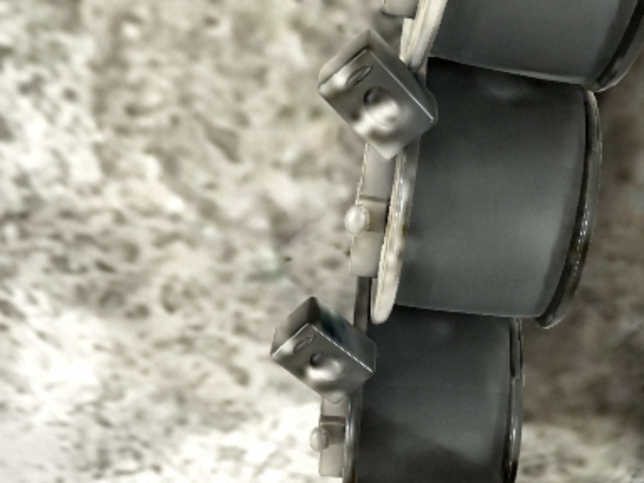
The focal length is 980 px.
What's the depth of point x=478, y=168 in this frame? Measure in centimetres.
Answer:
The camera is 10.1 cm from point x=478, y=168.
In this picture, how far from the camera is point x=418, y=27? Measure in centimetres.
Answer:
It's roughly 9.3 cm from the lens.
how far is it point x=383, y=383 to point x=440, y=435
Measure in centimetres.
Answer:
Just about 0.9 cm.
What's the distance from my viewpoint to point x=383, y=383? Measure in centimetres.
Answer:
I'd estimate 11.8 cm.
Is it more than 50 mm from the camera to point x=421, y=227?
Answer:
Yes
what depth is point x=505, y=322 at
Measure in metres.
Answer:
0.121 m from the camera.
